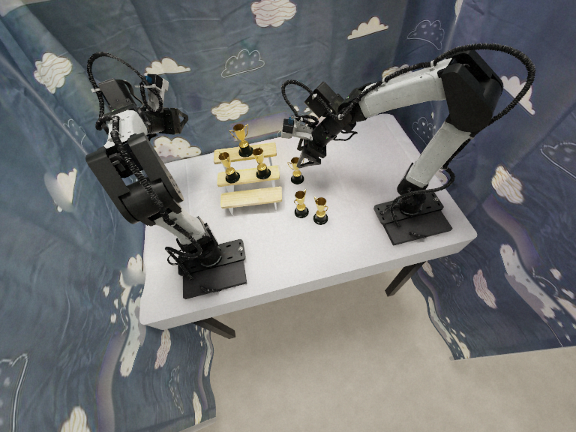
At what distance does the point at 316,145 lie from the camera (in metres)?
0.75

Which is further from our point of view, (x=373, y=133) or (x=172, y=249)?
(x=373, y=133)

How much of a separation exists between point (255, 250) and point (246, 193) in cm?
19.0

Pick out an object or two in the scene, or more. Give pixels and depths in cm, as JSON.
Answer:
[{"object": "gold trophy", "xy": [321, 201], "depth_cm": 78.0}]

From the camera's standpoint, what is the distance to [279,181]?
0.94 meters

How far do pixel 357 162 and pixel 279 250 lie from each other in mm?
439

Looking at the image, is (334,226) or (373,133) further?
(373,133)

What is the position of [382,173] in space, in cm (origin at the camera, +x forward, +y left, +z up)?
(91.2, -32.9, 14.8)

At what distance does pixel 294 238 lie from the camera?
81.2cm

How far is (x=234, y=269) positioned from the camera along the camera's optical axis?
75.9 cm

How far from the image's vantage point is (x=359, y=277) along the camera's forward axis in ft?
2.68

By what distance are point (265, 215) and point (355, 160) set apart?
1.284 feet

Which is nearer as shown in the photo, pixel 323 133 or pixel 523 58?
pixel 523 58

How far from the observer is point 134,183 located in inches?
16.94

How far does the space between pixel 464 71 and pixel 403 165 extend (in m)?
0.50

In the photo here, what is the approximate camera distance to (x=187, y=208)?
35.77 inches

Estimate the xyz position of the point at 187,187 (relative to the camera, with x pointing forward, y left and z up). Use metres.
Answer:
(0.959, 0.368, 0.103)

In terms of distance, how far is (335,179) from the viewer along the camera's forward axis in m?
0.92
